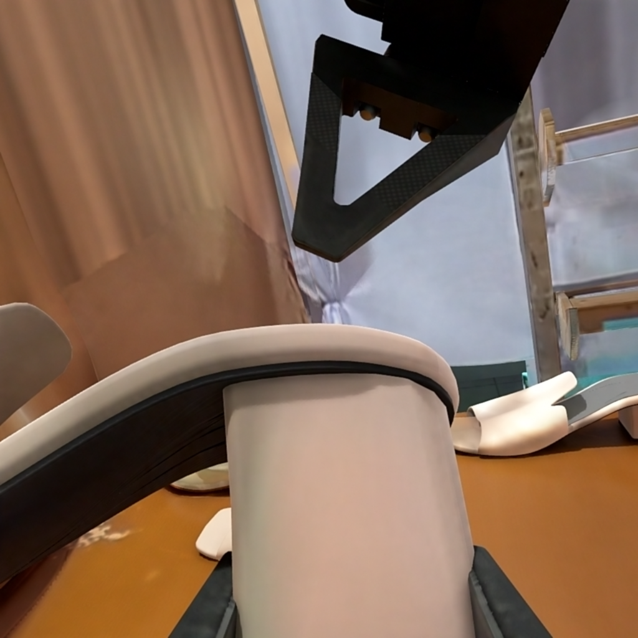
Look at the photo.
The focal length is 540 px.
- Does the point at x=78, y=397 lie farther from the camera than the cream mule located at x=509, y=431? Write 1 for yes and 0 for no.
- 0
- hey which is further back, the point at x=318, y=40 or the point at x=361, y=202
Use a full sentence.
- Between the point at x=318, y=40 and the point at x=361, y=202, the object deeper in the scene is the point at x=318, y=40.
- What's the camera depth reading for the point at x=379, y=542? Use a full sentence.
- The estimated depth of the point at x=379, y=542 from the camera is 83mm.
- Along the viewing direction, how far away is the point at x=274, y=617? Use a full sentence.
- Relative to the camera, the point at x=274, y=617 sits at a depth of 77mm.
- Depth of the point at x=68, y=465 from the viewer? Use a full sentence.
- The distance from the camera to the point at x=68, y=465 is 87mm.
